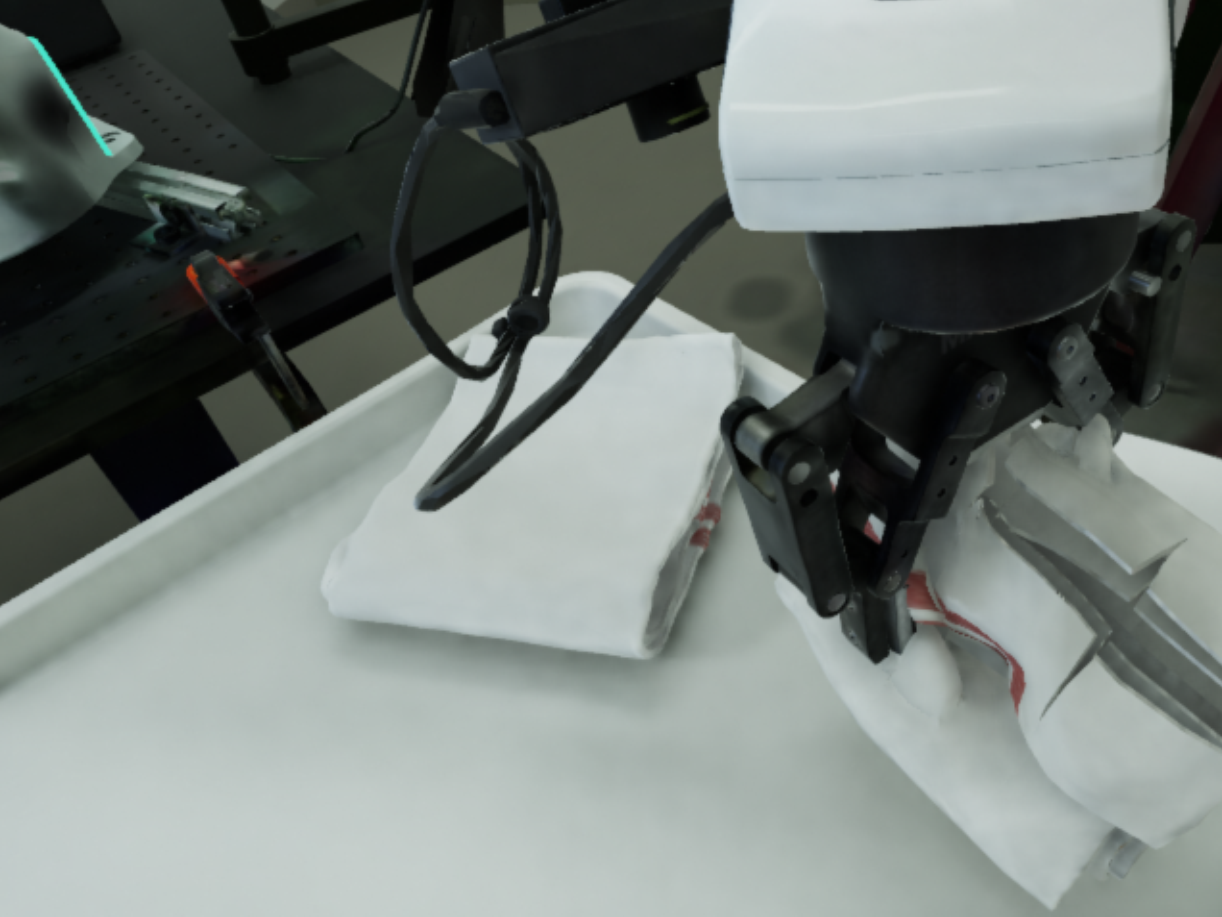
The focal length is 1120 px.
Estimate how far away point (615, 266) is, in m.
2.01
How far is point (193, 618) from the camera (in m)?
0.49
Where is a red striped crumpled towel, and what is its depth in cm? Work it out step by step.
Position in the image: (1036, 731)
Edge pixels: (905, 774), (1193, 515)
Size in pixels = √((1193 − 905)² + (774 − 515)²) = 387 px
True size ≈ 10.5 cm
Distance from the camera = focal length × true size ÷ size in pixels = 1120 × 10.5 ÷ 387 = 30.4 cm
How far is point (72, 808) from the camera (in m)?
0.42
